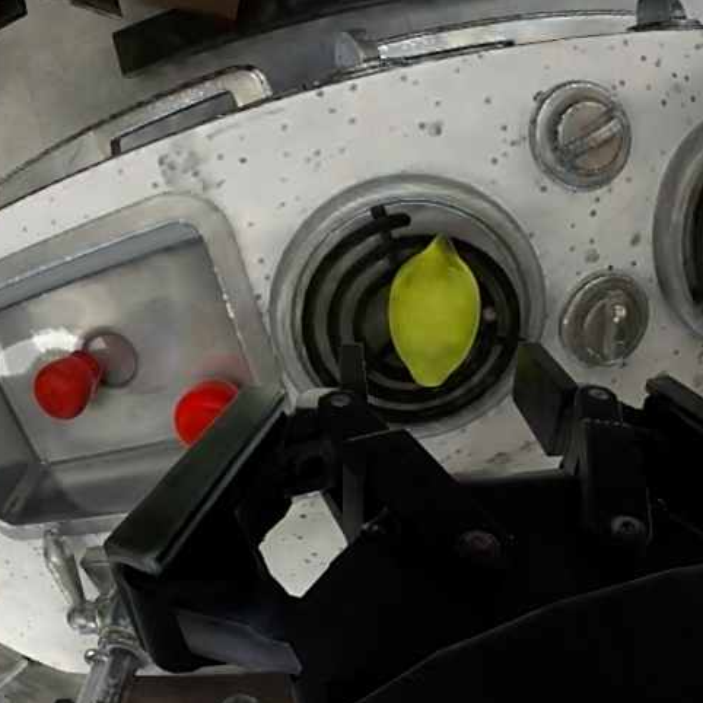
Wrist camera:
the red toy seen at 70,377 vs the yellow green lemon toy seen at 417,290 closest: The yellow green lemon toy
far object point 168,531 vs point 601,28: Point 601,28
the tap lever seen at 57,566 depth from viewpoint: 0.28 m
